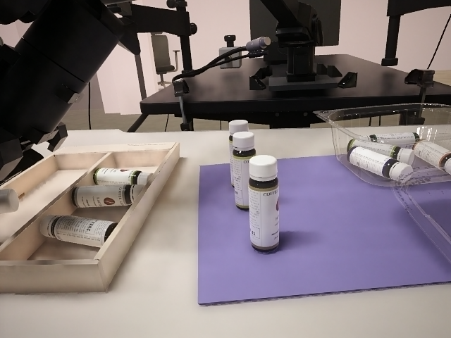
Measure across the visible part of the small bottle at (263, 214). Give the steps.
Physical span ≈ 2.3 cm
Endpoints: (249, 215), (278, 214)
Span in pixels = √((278 - 249)² + (215 - 214)²) = 29 px
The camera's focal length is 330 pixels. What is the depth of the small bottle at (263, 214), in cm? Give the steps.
Depth = focal length × physical span / span in pixels = 330 × 2.3 / 29 = 26.2 cm
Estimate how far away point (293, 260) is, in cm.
25.9
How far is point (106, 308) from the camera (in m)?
0.228
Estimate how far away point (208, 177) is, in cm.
42.0
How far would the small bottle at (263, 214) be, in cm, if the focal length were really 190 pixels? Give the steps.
Depth = focal length × physical span / span in pixels = 190 × 2.3 / 29 = 15.1 cm
